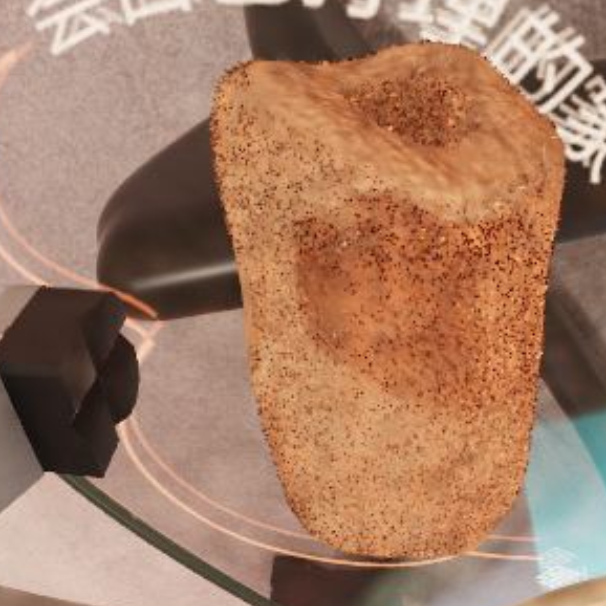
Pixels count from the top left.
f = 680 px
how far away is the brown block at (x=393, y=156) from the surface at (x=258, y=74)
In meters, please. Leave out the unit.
0.038
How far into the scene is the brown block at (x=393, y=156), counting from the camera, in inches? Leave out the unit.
5.8
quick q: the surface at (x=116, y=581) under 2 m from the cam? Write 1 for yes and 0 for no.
1
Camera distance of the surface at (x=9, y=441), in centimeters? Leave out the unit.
7.4
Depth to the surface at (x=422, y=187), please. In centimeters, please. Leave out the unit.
14.3
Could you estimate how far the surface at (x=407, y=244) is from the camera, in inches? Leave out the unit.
6.2
